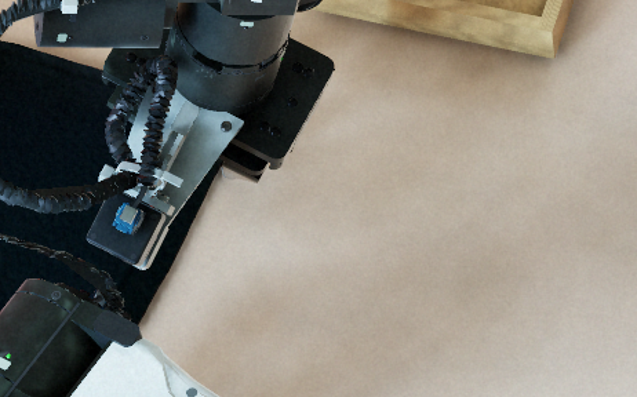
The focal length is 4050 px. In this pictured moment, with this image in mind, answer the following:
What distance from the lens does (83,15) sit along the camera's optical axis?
6.289 feet

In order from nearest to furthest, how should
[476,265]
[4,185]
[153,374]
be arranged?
[153,374], [4,185], [476,265]

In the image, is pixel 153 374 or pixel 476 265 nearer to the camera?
pixel 153 374

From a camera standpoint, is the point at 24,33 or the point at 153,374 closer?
the point at 153,374

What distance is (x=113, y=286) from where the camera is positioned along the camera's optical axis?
1.914 meters

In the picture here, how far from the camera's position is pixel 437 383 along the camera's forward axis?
2036mm

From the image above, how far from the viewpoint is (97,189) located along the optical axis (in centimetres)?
194.6

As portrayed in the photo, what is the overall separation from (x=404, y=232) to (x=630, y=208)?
0.117 meters

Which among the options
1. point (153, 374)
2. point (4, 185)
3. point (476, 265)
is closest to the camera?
point (153, 374)

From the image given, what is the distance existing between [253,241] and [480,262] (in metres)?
0.119

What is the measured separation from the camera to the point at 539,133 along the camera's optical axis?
2.108 meters

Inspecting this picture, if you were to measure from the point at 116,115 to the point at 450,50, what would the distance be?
9.01 inches

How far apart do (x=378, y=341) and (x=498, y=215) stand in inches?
3.72

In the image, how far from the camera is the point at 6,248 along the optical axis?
6.887 feet

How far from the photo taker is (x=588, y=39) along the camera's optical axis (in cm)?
213.6

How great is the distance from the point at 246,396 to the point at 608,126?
24.1cm

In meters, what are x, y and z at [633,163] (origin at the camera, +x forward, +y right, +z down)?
(2.092, 0.163, -0.018)

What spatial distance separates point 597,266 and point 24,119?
317mm

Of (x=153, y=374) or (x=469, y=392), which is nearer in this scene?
(x=153, y=374)

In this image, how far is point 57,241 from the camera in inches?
82.61

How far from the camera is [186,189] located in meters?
2.005

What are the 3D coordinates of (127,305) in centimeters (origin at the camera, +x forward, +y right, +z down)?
(207.4, -9.8, 5.5)

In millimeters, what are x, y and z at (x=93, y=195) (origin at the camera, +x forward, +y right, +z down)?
(1942, -108, -2)
